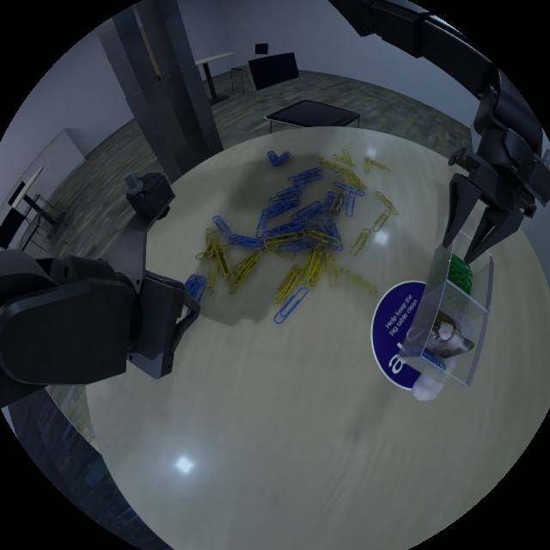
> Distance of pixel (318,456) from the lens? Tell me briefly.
6.0 inches from the camera.
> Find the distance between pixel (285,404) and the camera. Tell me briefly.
Somewhere near 7.1 inches.
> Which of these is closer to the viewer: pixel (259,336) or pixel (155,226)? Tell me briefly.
Pixel (259,336).
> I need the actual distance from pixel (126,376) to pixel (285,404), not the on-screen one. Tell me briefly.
I get 7.9 inches.
